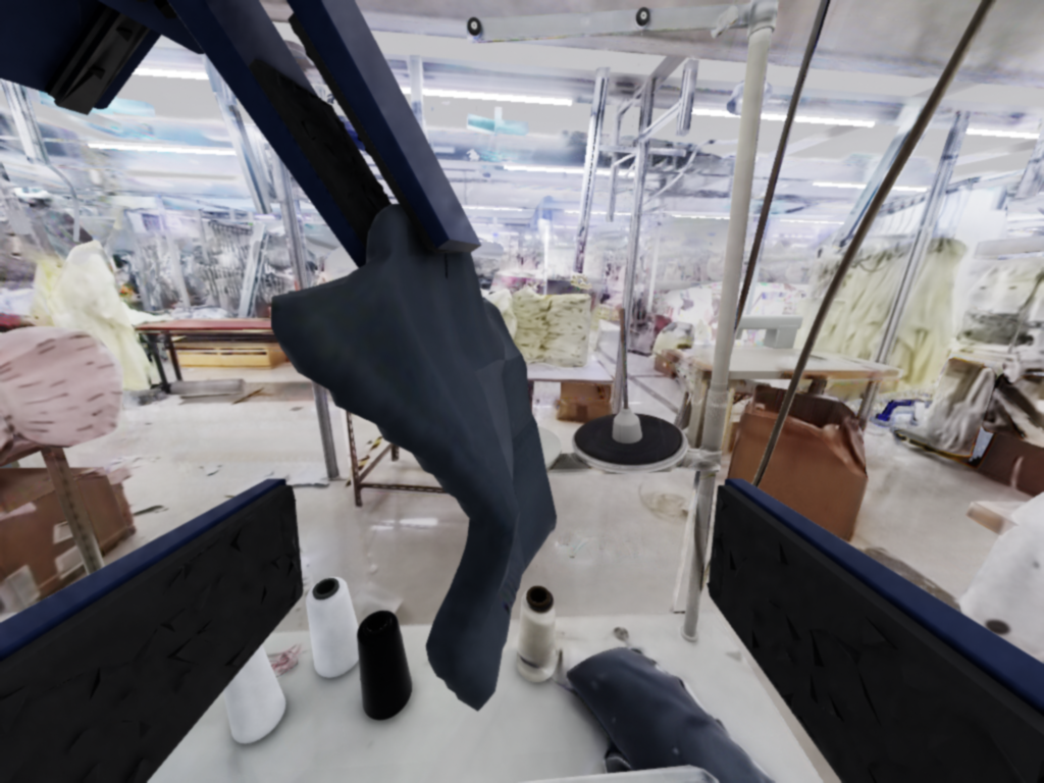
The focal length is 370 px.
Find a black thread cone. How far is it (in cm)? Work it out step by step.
Pixel: (382, 685)
Edge pixels: (380, 610), (389, 718)
Span in the image = √((389 − 380)² + (718 − 610)²) = 108 px
Actual span ≈ 11.9 cm
Depth = focal length × actual span ÷ span in the image = 370 × 11.9 ÷ 108 = 40.8 cm
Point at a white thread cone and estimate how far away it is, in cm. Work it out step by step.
Pixel: (537, 635)
Edge pixels: (535, 586), (535, 682)
Span in the image = 682 − 586 = 96 px
Actual span ≈ 11.3 cm
Depth = focal length × actual span ÷ span in the image = 370 × 11.3 ÷ 96 = 43.6 cm
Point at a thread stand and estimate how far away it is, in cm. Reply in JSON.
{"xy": [616, 439], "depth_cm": 40.8}
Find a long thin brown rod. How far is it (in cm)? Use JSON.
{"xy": [828, 301], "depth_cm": 27.2}
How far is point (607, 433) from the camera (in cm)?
42.5
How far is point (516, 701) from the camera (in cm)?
42.6
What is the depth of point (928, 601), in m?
0.04
